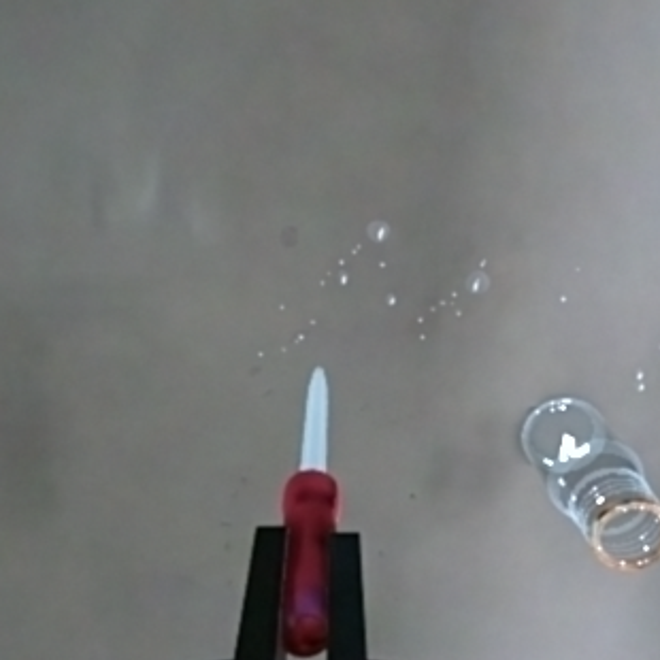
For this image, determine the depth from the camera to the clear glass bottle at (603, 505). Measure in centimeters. 28.3
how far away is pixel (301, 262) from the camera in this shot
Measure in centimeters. 33.7
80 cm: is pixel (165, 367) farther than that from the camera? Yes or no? No
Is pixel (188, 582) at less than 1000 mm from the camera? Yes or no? Yes
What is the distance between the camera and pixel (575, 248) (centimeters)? 32.6
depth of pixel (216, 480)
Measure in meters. 0.401
